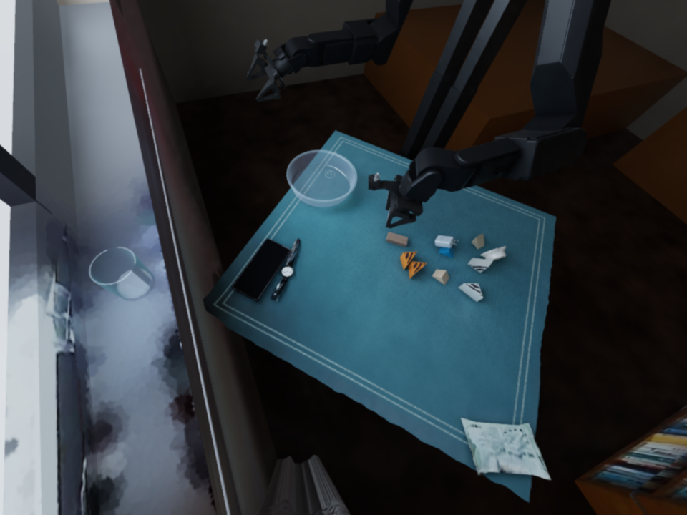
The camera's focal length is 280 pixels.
**From the camera's point of view, is the black phone at column 257, row 280 or the drinking glass at column 132, row 285 farther away?**
The black phone.

**Which is further into the scene, the white sachet at column 512, row 443 or the clear plastic bowl at column 331, row 171?**
The clear plastic bowl.

**Pick the farther one: pixel column 362, row 23 or the wristwatch at column 289, row 273.**
Pixel column 362, row 23.

